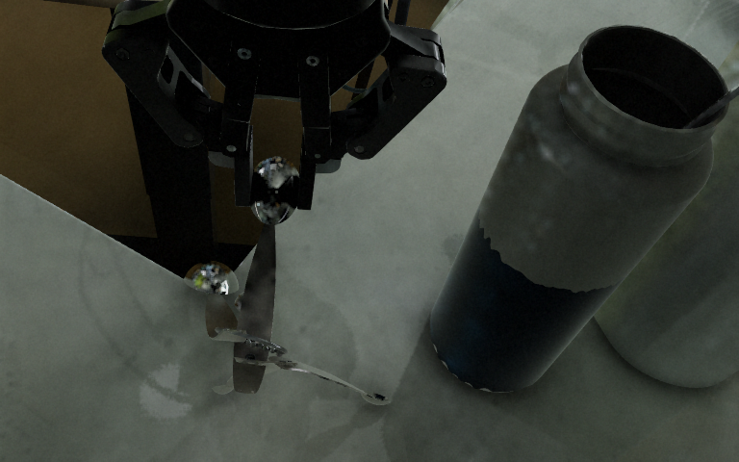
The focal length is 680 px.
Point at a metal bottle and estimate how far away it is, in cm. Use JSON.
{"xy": [630, 153], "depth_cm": 23.2}
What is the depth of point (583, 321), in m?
0.320
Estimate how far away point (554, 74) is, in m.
0.265
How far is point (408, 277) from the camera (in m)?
0.416
